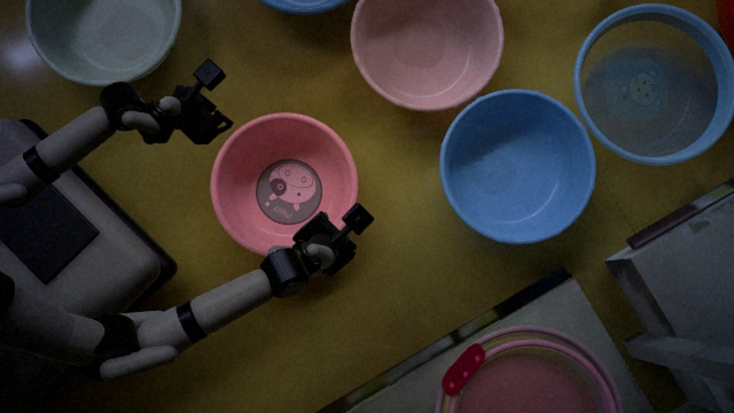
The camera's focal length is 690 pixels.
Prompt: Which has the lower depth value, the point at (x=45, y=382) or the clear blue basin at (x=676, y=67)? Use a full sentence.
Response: Of the point at (x=45, y=382) and the clear blue basin at (x=676, y=67), the lower depth value goes to the point at (x=45, y=382).

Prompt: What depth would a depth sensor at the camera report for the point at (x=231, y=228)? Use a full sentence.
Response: The distance between the camera and the point at (x=231, y=228) comes out to 150 centimetres.

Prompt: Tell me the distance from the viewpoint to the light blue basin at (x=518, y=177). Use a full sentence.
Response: The distance between the camera and the light blue basin at (x=518, y=177) comes out to 164 centimetres.

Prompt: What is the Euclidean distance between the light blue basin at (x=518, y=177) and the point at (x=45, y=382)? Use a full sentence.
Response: The distance separating the light blue basin at (x=518, y=177) and the point at (x=45, y=382) is roughly 113 centimetres.

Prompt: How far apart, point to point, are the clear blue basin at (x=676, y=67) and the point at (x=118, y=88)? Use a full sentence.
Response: Going straight from the clear blue basin at (x=676, y=67) to the point at (x=118, y=88) covers 129 centimetres.

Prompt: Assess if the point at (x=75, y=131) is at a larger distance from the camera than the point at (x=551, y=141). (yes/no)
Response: no

